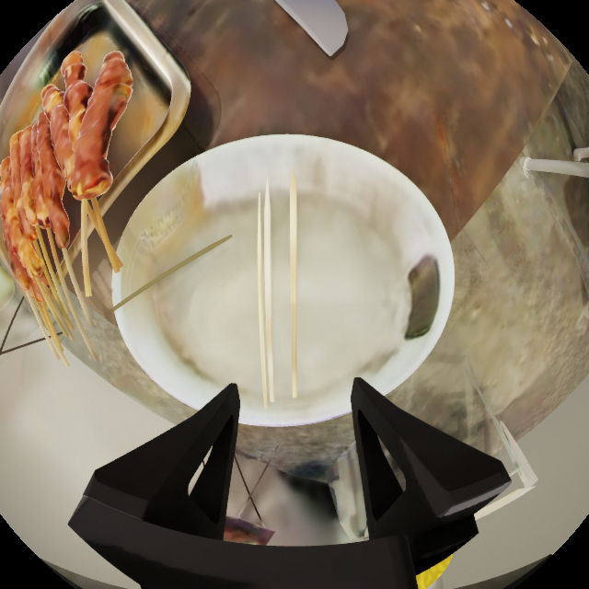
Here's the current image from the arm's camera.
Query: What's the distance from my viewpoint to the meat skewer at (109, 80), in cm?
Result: 10.1 centimeters.
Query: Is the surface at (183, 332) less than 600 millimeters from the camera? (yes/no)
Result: Yes.
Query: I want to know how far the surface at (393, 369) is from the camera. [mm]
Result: 228 millimeters.
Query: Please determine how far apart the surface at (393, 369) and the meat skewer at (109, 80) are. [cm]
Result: 35.0 centimeters.
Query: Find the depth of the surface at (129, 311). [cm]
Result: 19.8 centimeters.
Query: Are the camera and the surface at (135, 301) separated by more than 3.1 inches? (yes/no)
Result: Yes.
